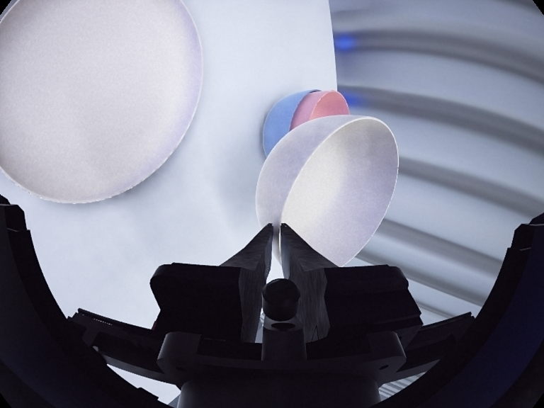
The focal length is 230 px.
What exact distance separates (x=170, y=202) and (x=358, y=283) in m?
0.223

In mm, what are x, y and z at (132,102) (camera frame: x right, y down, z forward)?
(-125, -91, 164)

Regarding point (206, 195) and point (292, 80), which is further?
point (292, 80)

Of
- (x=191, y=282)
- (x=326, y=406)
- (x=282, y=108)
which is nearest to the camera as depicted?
(x=326, y=406)

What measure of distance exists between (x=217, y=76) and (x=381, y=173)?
0.207 m

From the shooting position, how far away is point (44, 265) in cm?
13.1

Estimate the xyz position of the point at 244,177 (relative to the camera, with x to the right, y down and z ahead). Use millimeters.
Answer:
(-39, -37, 312)

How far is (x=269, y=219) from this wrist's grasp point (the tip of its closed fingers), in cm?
0.9

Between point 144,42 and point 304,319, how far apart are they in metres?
0.242

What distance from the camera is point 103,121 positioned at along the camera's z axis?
5.85 inches

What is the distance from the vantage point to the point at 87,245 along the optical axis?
16.7 centimetres

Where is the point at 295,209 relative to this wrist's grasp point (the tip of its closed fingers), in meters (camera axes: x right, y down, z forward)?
(0.020, -0.012, 0.081)

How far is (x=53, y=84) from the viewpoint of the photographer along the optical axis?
0.101 m

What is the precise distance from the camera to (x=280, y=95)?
31.8 centimetres

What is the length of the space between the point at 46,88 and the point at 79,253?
152mm

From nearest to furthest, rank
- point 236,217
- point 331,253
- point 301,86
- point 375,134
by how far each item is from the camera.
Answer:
1. point 375,134
2. point 331,253
3. point 236,217
4. point 301,86

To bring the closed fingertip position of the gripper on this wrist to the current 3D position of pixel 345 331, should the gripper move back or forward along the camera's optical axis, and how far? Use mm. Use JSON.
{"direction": "back", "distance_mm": 89}

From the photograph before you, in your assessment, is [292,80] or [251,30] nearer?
[251,30]

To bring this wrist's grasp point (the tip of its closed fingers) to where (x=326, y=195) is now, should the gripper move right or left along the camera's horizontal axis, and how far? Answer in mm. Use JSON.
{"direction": "right", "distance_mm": 55}

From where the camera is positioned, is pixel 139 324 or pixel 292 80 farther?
pixel 292 80

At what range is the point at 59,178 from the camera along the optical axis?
0.416 feet

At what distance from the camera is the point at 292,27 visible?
0.285 meters

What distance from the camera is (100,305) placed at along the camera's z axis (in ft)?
0.610

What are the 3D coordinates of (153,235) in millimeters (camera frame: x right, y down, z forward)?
(-130, 35, 226)

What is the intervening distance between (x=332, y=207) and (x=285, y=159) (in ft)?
0.411

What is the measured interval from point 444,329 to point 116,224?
0.841ft

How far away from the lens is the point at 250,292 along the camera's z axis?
0.078 meters
